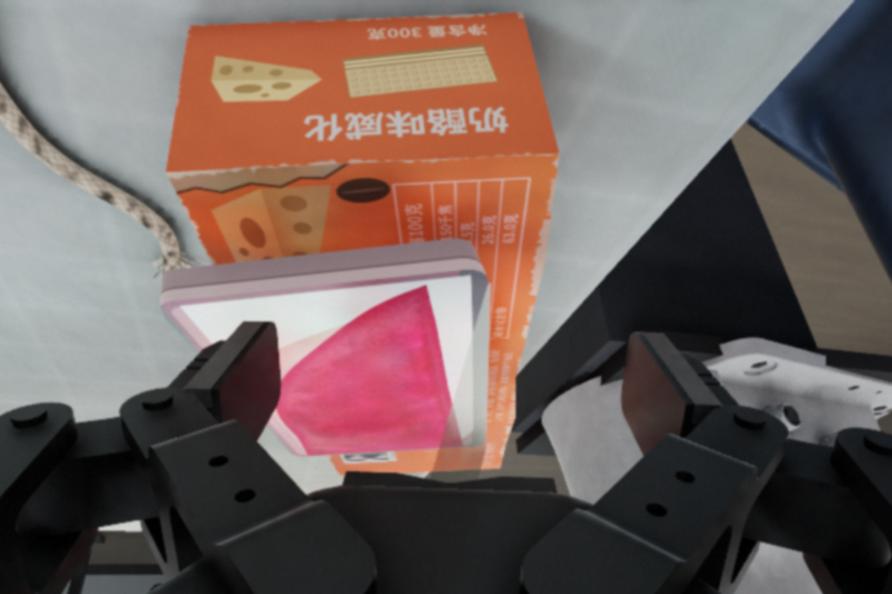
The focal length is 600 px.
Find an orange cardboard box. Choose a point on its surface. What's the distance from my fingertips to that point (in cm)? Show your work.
Where the fingertips would meet: pixel (451, 352), depth ≈ 15.4 cm
Orange cardboard box: pixel (350, 172), depth ≈ 12.7 cm
Ahead = object depth − fingertip depth = 12.7 − 15.4 = -2.7 cm
Right of the fingertips ≈ -2.2 cm
Down from the fingertips ≈ -4.0 cm
Total distance = √(ahead² + right² + down²) = √((-2.7)² + (-2.2)² + (-4.0)²) = 5.3 cm
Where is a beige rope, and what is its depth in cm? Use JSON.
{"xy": [67, 167], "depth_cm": 18.6}
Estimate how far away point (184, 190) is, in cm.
13.0
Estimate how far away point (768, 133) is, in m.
0.390
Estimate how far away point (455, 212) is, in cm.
14.0
